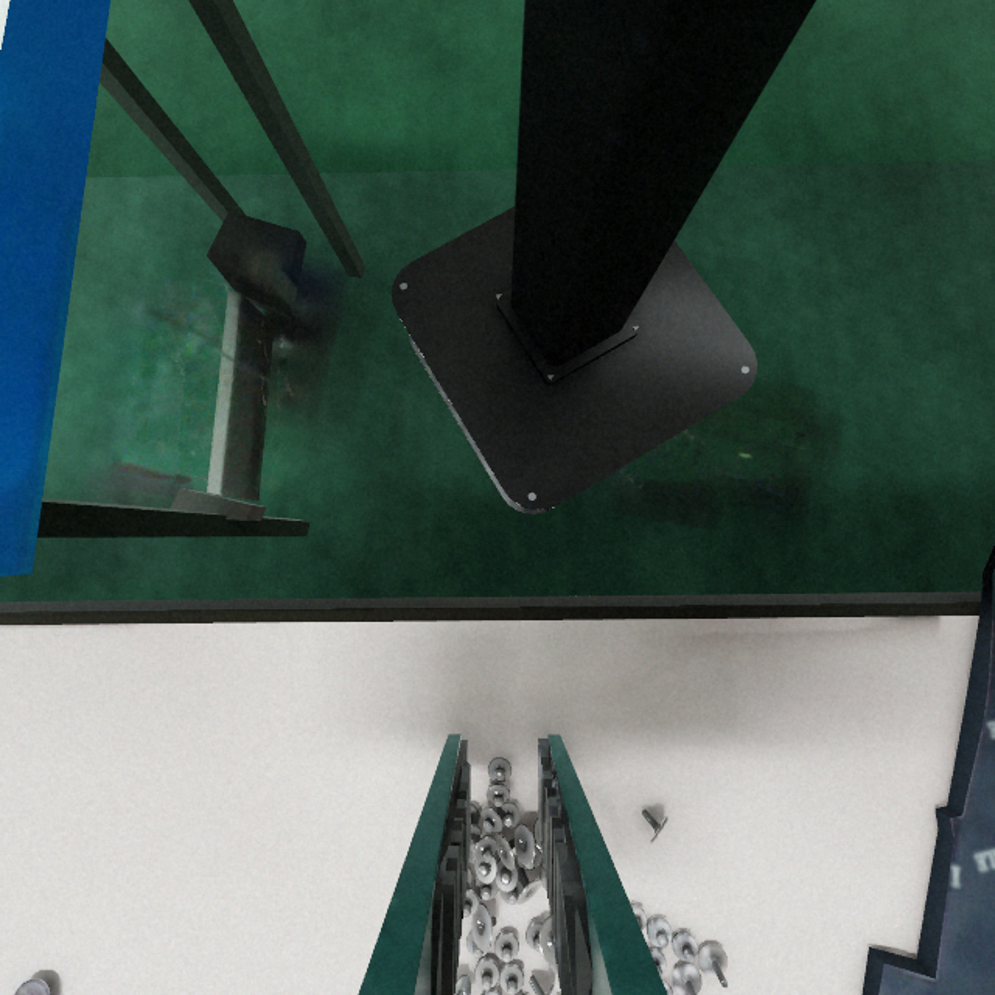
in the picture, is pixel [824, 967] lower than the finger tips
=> Yes.
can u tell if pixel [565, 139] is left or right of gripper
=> Right for pixel [565, 139].
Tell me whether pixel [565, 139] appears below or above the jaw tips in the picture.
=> In the picture, pixel [565, 139] is above the jaw tips.
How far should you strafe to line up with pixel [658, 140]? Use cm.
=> Roughly 11.1 cm right for pixel [658, 140].
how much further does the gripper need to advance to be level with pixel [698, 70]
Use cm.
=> 6.5 cm along the approach axis.
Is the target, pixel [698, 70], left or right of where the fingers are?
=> Going by the photo, right.
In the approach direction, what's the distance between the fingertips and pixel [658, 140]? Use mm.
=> About 96 mm.
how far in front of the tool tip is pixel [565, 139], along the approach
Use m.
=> Something like 0.122 m.
